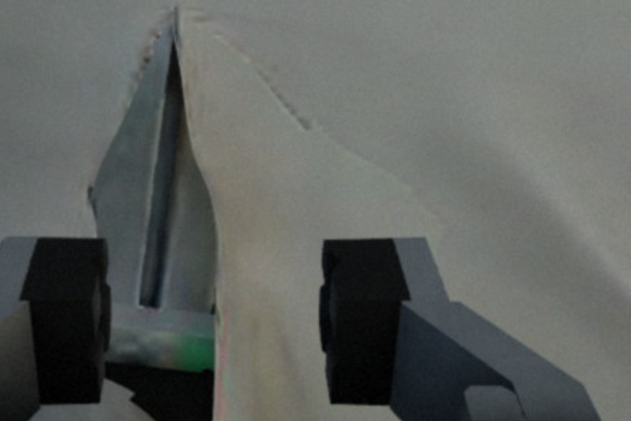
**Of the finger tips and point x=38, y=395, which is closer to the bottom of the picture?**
point x=38, y=395

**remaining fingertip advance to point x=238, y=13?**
11.4 in

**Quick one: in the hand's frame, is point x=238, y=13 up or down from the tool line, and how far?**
down 2.6 in

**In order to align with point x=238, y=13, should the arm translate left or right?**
right

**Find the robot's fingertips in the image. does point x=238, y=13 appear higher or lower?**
higher

